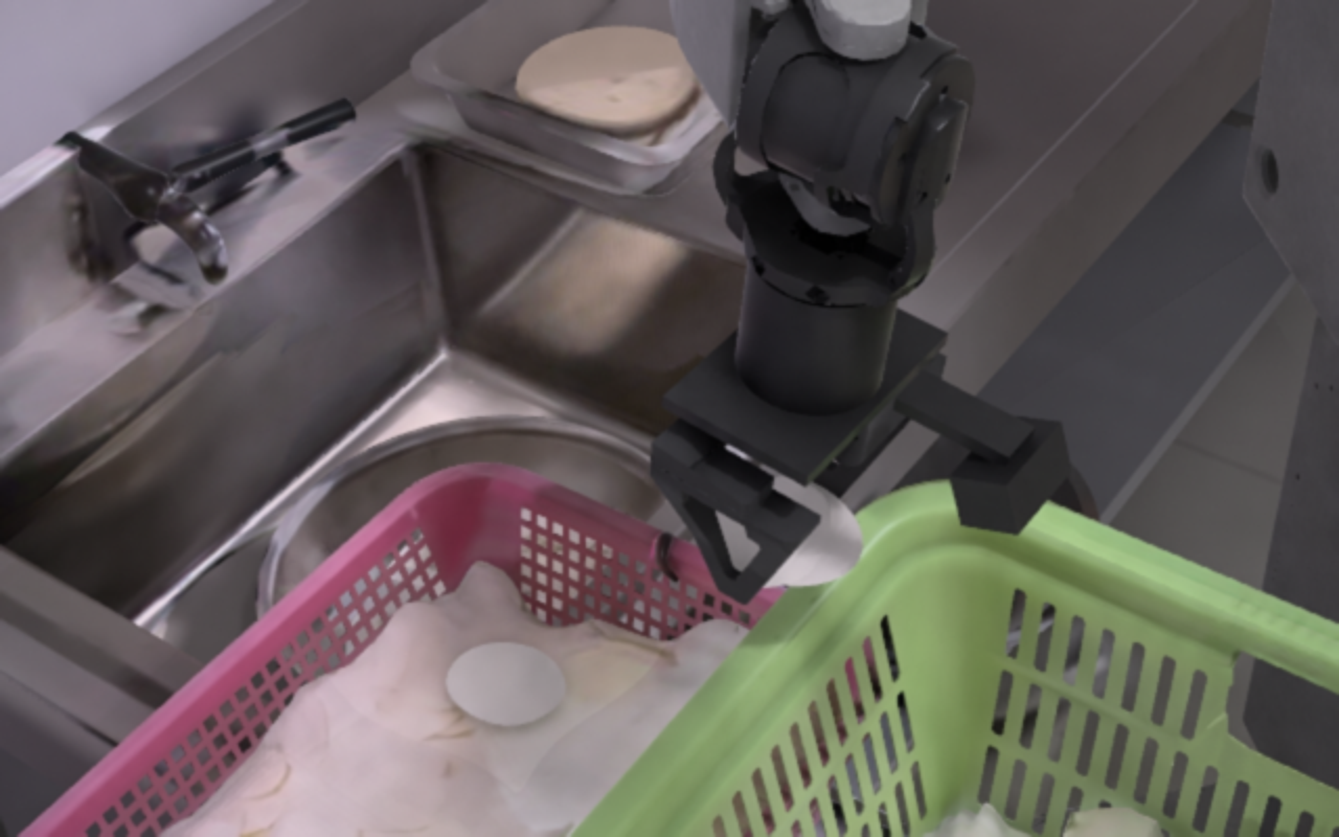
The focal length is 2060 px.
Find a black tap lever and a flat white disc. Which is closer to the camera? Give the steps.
Black tap lever: pixel (339, 116), depth ~ 149.2 cm
Flat white disc: pixel (528, 685), depth ~ 107.7 cm
Comparison: 107.7 < 149.2
Closer: flat white disc
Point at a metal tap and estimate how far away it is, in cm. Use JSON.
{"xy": [191, 222], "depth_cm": 144.9}
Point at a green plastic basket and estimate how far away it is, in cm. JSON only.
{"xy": [957, 576], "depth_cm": 94.6}
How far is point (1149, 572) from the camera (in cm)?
89.5
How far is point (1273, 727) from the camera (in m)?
1.410
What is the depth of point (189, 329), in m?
1.532
